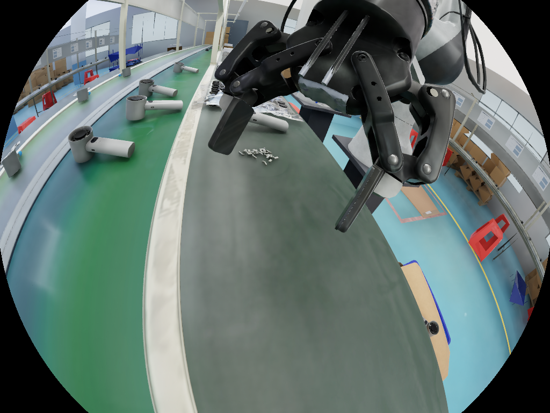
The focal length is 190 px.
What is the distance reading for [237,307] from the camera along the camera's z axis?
0.535 ft

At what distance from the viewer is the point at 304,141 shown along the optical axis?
43.4 centimetres

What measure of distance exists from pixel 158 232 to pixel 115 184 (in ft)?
0.46

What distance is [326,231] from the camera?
0.847 feet

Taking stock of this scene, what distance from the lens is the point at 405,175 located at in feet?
0.26

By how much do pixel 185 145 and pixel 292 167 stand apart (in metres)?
0.20

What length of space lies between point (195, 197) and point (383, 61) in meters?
0.25

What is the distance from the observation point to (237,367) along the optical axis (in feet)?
0.41

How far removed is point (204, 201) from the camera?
24.0 centimetres

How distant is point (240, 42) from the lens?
0.322ft

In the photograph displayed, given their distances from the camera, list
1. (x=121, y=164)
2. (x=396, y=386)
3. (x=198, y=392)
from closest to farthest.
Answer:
(x=198, y=392)
(x=396, y=386)
(x=121, y=164)

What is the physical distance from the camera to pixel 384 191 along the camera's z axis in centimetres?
8.5

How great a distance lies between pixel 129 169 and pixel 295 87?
29.9 centimetres

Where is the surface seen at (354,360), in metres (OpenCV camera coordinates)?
(0.084, 0.162, 0.144)

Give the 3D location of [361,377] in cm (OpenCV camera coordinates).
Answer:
(9.1, 18.0, 13.0)

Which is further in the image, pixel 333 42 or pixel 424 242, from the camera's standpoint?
pixel 424 242

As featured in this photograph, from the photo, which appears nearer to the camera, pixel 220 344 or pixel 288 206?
pixel 220 344

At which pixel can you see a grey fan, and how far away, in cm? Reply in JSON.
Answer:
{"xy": [88, 143], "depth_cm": 22.3}
